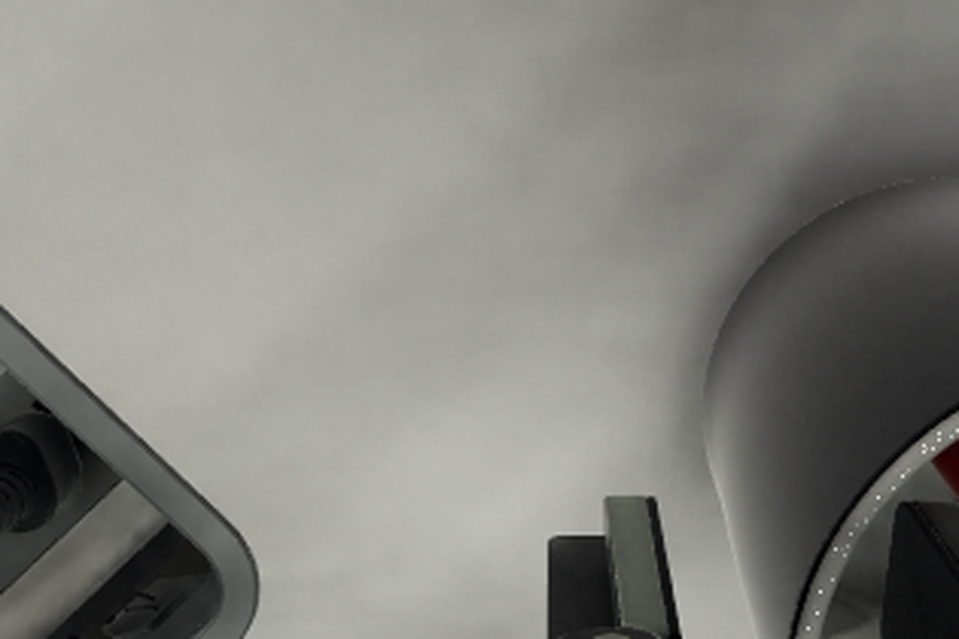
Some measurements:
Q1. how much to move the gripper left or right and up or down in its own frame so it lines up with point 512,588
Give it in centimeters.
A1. left by 3.5, down by 4.2

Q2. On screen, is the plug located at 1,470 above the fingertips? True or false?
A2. True.

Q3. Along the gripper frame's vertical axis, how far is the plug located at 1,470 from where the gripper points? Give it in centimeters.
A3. down by 2.4

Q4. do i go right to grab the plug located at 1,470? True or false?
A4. False.

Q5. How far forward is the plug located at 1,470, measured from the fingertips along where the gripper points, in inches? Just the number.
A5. 3.6

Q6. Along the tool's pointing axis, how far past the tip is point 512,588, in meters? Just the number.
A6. 0.074

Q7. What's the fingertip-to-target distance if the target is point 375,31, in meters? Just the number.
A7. 0.111

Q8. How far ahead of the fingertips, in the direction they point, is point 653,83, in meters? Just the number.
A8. 0.074

